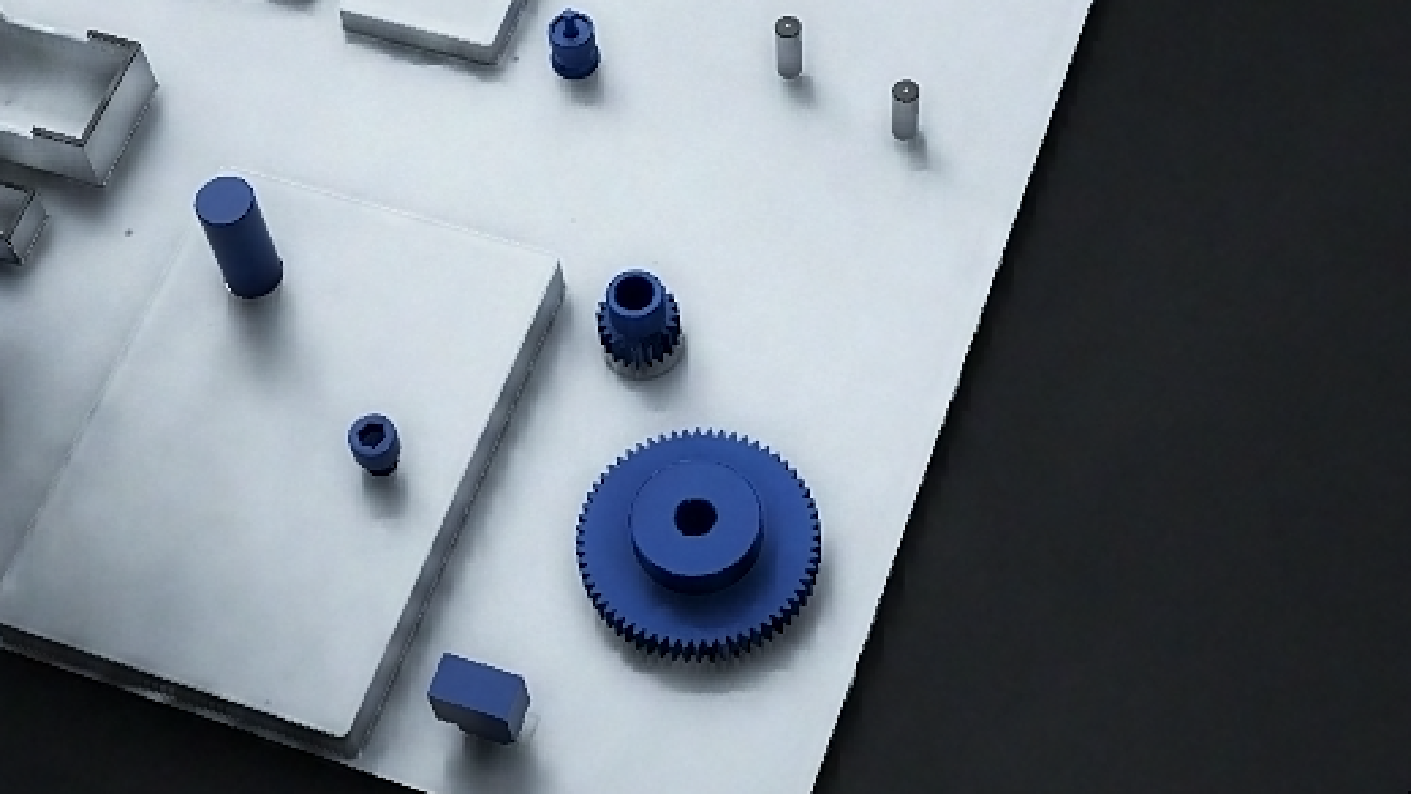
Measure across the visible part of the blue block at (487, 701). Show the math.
Physical size ≈ 2.5 cm
Opposite edges: (429, 684), (524, 713)
Size in the image = √((524 - 429)² + (713 - 684)²) = 99 px
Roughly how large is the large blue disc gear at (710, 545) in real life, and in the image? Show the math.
Physical size ≈ 6.3 cm
Opposite edges: (577, 545), (821, 545)
Size in the image = 821 - 577 = 244 px
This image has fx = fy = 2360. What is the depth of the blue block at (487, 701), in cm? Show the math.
Distance = focal length · physical size / size in the image = 2360 · 2.5 / 99 = 59.6 cm
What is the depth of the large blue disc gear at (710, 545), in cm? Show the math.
Distance = focal length · physical size / size in the image = 2360 · 6.3 / 244 = 60.9 cm
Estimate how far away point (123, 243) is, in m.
0.686
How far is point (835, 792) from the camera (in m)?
0.591
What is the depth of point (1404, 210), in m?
0.650
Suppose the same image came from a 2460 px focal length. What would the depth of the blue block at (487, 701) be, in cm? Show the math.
Distance = focal length · physical size / size in the image = 2460 · 2.5 / 99 = 62.1 cm
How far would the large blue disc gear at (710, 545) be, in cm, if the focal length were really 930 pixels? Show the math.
Distance = focal length · physical size / size in the image = 930 · 6.3 / 244 = 24.0 cm
